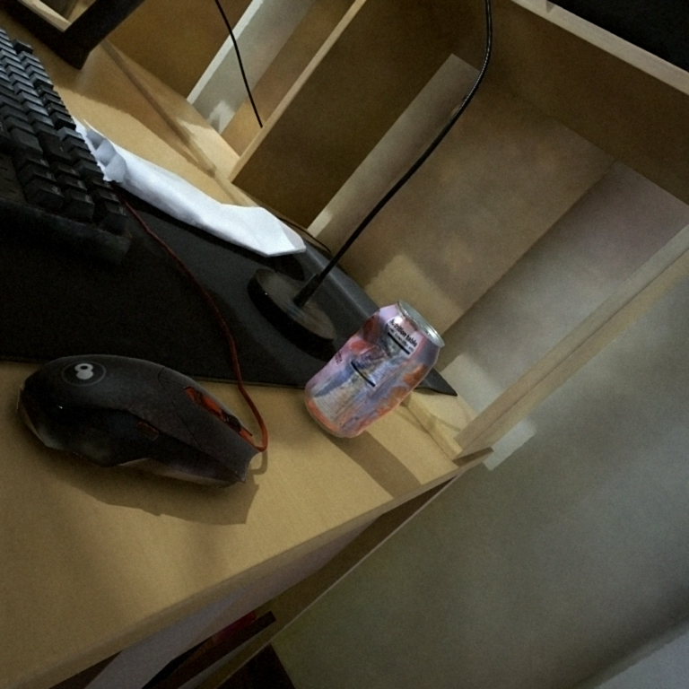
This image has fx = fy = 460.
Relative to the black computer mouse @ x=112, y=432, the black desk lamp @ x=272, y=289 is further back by 30.8 cm.
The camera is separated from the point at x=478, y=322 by 86.5 cm.
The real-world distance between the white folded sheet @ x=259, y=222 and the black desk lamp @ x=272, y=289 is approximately 21.1 cm.
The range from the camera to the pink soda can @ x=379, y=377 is 37.5 cm.
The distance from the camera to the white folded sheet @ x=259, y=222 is 67.7 cm.
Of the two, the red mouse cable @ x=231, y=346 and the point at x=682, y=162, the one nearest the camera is the red mouse cable @ x=231, y=346.
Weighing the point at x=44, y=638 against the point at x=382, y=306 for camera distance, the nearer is the point at x=44, y=638.
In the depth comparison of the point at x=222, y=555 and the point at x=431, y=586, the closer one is the point at x=222, y=555.
